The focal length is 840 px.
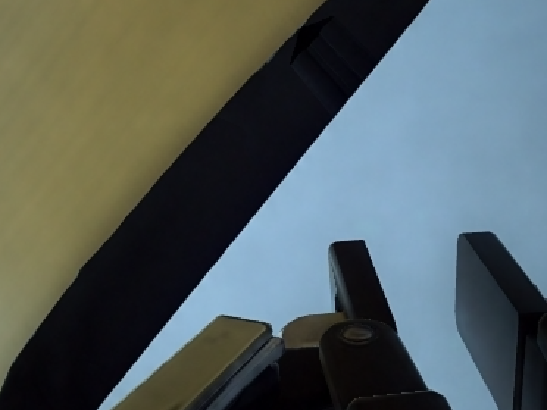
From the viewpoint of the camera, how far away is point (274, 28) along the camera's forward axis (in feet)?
0.892

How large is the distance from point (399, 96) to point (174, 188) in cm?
8.7

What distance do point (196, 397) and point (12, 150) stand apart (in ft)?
0.817

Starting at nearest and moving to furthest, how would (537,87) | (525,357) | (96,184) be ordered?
1. (525,357)
2. (537,87)
3. (96,184)

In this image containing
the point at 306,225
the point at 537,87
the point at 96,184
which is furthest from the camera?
the point at 96,184

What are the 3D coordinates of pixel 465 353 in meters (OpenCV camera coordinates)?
(0.046, 0.036, 0.206)

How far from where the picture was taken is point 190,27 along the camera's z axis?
290 mm

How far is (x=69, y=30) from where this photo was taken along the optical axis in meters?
0.320

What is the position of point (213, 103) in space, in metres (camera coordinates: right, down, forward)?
(-0.020, -0.034, 0.281)

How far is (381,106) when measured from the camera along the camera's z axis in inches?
8.87

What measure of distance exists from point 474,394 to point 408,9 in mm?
107

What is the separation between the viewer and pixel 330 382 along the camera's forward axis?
117mm

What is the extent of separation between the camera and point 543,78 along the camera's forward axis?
20.5 centimetres

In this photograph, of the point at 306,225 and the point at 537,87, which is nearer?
the point at 537,87

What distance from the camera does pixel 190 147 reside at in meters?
0.274

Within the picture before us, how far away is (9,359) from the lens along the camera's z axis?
0.317m

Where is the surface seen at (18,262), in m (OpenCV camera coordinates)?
(-0.099, 0.022, 0.321)

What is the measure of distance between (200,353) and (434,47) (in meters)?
0.132

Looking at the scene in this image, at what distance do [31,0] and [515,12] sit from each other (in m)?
0.203

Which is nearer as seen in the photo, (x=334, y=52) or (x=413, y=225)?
(x=413, y=225)

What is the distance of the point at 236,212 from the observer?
261mm

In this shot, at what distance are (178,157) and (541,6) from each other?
123 mm

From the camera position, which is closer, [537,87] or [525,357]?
[525,357]
